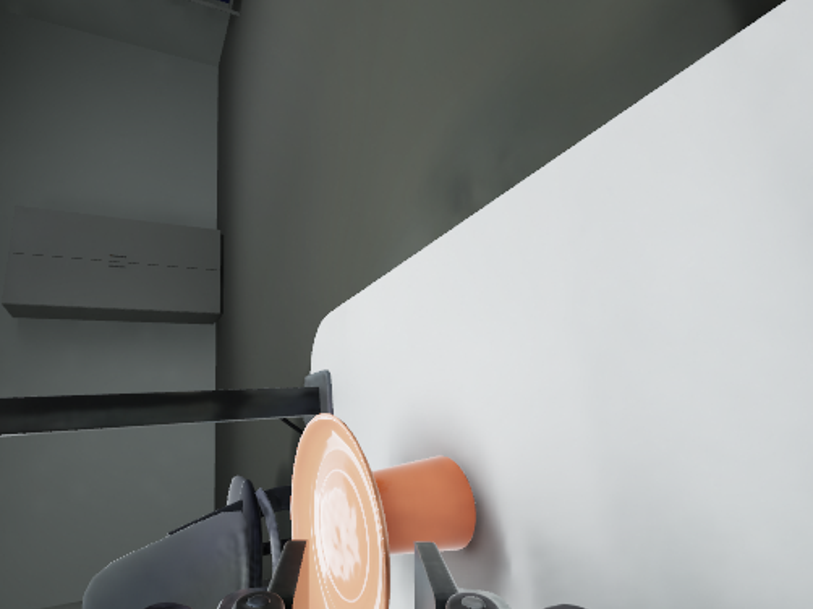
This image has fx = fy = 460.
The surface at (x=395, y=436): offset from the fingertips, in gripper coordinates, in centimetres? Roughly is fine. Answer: Right 2 cm; up 2 cm; forward 12 cm
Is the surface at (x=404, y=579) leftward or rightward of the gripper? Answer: Right
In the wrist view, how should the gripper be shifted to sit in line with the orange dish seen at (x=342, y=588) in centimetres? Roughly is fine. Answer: Left 1 cm; down 3 cm
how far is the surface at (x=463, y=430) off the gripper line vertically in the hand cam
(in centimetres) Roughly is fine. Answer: Up 3 cm
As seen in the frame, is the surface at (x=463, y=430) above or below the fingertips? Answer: Above
